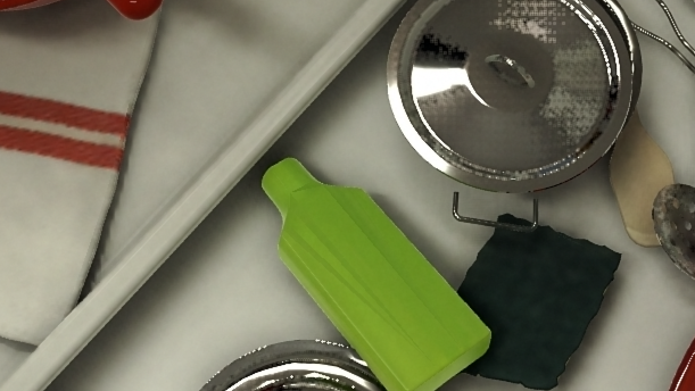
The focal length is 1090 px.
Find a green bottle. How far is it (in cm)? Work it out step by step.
Location: (319, 219)
Edges: (275, 164), (452, 377)
Span in the image = √((452 - 275)² + (377 - 164)²) = 277 px
Actual span ≈ 11.3 cm
Distance from the camera = focal length × actual span / span in the image = 1090 × 11.3 / 277 = 44.5 cm
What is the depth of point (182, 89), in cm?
47.2
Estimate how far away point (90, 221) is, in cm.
44.3
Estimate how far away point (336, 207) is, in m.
0.437
